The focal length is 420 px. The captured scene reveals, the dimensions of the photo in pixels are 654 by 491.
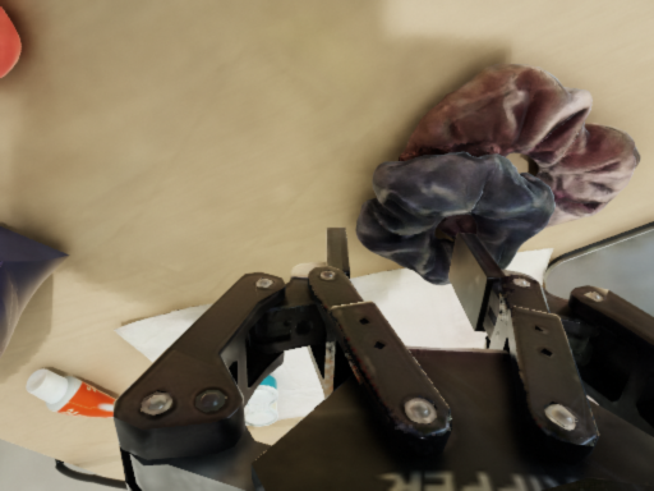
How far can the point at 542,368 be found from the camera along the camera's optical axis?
86 millimetres

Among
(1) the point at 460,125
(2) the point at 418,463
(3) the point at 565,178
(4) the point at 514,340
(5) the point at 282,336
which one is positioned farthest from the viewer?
(3) the point at 565,178

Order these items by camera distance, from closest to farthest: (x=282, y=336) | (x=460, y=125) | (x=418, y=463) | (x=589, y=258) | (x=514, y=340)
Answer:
(x=418, y=463)
(x=514, y=340)
(x=282, y=336)
(x=460, y=125)
(x=589, y=258)

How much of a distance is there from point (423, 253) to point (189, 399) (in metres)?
0.169

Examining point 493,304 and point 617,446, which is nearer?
point 617,446

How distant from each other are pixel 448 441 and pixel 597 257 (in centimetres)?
24.5

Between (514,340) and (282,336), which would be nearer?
(514,340)

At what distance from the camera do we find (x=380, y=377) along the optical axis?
0.081 m

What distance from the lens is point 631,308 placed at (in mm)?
116

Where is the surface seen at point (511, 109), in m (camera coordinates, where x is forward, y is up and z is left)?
(0.176, 0.057, -0.077)

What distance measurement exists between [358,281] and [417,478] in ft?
0.653

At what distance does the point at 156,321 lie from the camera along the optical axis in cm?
26.9

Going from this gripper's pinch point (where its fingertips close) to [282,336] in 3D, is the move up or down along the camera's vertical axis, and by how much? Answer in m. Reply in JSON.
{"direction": "down", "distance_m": 0.025}

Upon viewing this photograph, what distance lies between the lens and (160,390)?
0.081 meters

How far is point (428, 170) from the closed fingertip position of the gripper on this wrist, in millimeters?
39

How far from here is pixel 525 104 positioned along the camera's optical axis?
17.6cm

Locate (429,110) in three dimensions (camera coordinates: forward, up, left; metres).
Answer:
(0.187, 0.059, -0.045)

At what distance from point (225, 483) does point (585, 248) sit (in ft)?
0.884

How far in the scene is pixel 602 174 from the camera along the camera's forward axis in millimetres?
203

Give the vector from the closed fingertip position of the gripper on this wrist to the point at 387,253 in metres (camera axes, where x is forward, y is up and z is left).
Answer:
(0.051, -0.003, -0.003)

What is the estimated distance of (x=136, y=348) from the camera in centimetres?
28.4

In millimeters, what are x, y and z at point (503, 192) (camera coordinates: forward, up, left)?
(189, 24, -79)

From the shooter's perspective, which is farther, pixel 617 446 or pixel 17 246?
pixel 17 246

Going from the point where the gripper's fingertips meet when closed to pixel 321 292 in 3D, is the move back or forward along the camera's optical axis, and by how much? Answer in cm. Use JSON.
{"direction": "back", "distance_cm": 5.8}

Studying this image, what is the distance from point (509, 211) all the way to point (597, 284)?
14.3cm

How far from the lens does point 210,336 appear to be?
0.097 metres

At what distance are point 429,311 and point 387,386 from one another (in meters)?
0.229
